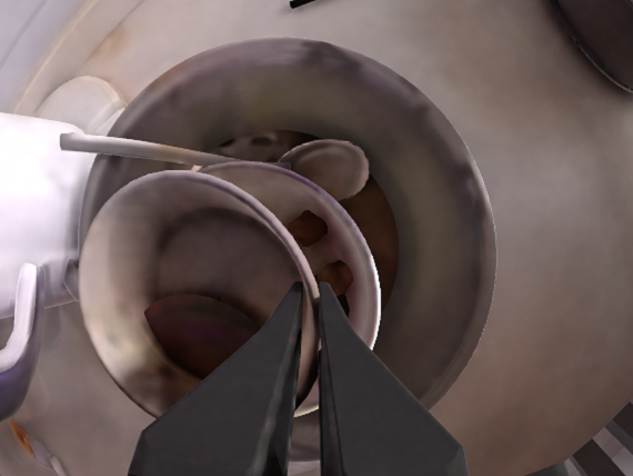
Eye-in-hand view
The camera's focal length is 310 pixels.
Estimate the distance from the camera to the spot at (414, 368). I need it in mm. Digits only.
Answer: 138
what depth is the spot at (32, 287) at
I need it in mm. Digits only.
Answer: 120
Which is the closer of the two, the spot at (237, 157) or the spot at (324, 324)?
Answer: spot at (324, 324)
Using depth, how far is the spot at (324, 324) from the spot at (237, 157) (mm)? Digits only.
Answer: 146
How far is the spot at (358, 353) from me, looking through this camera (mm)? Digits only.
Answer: 64
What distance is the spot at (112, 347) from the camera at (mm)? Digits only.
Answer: 118
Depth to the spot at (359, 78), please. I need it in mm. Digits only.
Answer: 122
